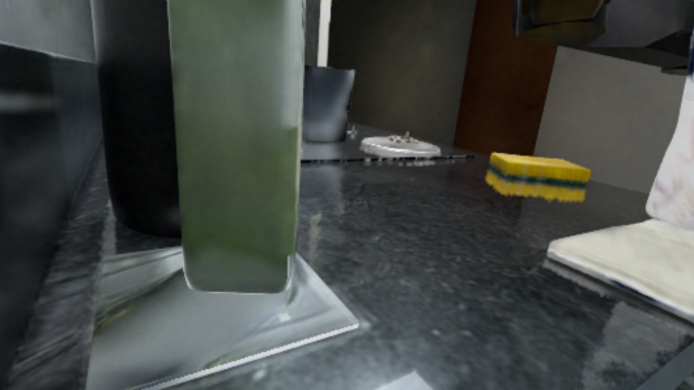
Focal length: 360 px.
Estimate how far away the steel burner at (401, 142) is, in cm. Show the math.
Physical span ~ 12.5 cm
Edge pixels: (363, 139), (436, 146)
Apparent span = sqrt((436 - 363)**2 + (146 - 139)**2) = 73 px
Distance = focal length * physical span / apparent span = 360 * 12.5 / 73 = 61.6 cm
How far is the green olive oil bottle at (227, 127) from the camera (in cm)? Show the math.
Physical span ~ 4.6 cm
Edge pixels: (175, 127), (301, 127)
Apparent span = 301 - 175 = 126 px
Distance = focal length * physical span / apparent span = 360 * 4.6 / 126 = 13.1 cm
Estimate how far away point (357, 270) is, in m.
0.197
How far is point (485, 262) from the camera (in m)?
0.221
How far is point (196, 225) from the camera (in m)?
0.142
